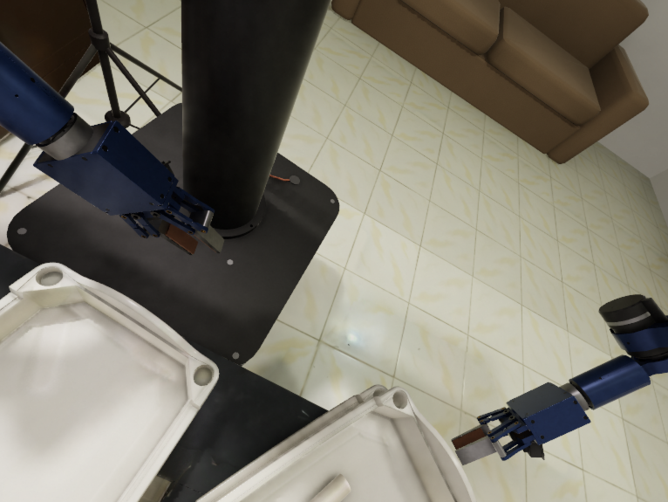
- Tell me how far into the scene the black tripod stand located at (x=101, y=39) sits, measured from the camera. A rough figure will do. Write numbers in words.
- Seventy-seven centimetres
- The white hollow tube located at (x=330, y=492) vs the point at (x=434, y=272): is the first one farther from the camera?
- No
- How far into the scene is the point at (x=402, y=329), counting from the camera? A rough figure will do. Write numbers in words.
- One hundred twenty-one centimetres
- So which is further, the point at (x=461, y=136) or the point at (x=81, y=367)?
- The point at (x=461, y=136)
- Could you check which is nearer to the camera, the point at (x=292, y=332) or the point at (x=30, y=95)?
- The point at (x=30, y=95)
